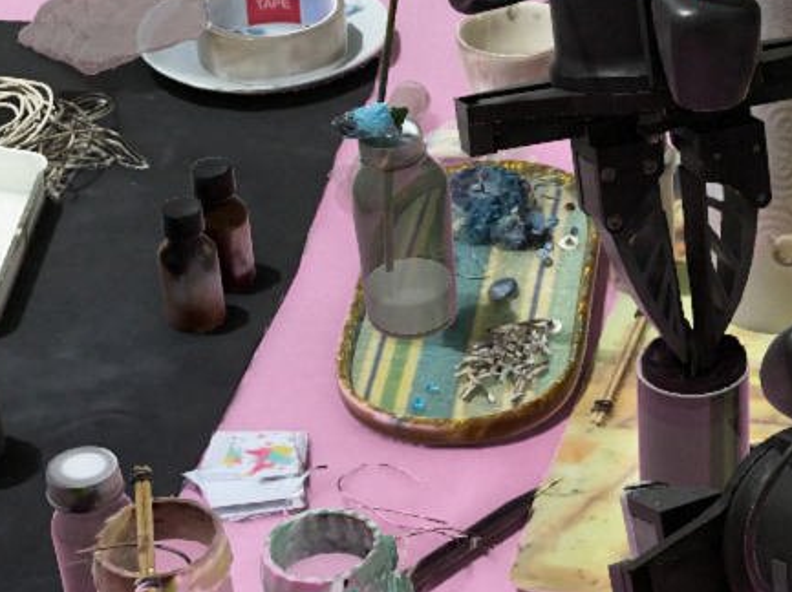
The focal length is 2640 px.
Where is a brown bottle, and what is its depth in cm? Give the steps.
Pixel: (192, 291)
Edge pixels: (163, 289), (221, 280)
Size in pixels = √((221 - 163)² + (289 - 280)²) = 59 px
Actual size ≈ 2.8 cm
Distance from the camera = focal length · actual size / size in pixels = 2640 · 2.8 / 59 = 125.3 cm
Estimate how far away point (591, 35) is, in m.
0.914
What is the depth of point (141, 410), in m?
1.235
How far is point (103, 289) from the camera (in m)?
1.325
